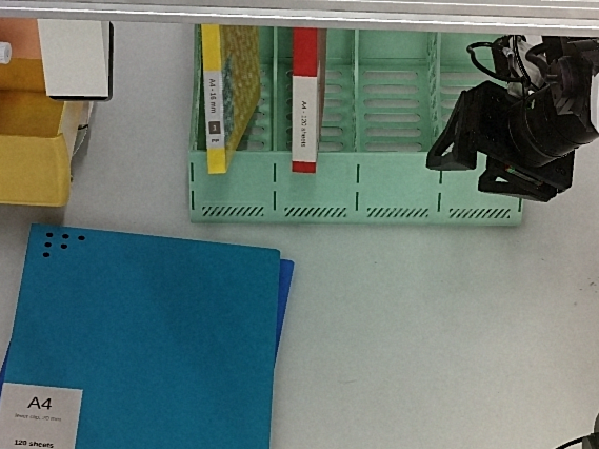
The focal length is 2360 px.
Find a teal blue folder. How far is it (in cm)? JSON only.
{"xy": [160, 338], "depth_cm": 214.3}
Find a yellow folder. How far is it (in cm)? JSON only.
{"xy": [226, 119], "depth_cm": 217.6}
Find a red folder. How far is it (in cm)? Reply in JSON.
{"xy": [312, 40], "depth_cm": 213.5}
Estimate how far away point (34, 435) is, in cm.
203.6
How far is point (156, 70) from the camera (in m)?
2.482
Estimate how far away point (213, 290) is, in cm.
220.0
